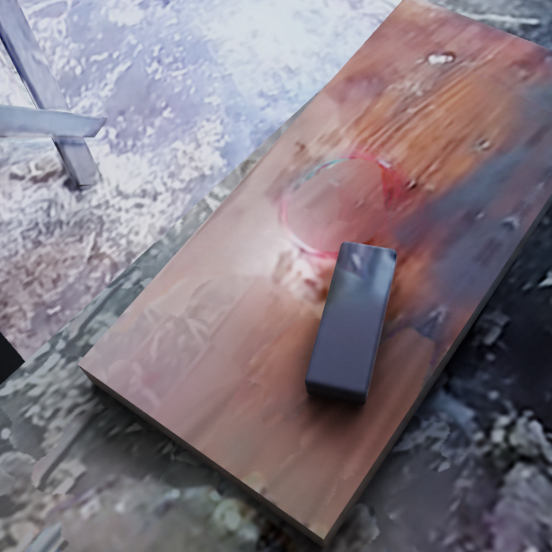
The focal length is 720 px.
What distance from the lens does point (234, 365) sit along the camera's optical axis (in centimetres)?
36.6

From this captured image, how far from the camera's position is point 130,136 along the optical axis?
1.499 meters

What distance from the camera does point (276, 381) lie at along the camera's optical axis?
1.179ft

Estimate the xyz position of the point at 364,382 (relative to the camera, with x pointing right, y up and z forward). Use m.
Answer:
(0.042, -0.050, 0.337)

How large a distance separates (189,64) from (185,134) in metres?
0.206

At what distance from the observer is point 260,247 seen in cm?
40.1

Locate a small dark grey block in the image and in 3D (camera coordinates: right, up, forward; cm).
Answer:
[337, 355], at (3.0, -3.8, 34.6)

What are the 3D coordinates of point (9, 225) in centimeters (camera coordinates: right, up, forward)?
(-52.0, 9.8, 140.8)

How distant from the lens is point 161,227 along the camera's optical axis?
1370mm

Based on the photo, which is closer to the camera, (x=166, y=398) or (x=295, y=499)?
(x=295, y=499)

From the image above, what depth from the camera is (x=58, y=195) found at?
143.6 centimetres

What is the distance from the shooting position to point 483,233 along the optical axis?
0.392 metres

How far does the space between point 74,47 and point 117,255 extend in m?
0.605

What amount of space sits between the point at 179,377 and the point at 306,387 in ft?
0.218

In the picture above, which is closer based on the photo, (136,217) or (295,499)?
(295,499)

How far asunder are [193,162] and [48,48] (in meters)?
0.516

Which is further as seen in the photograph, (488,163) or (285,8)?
(285,8)

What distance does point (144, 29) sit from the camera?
1670 mm
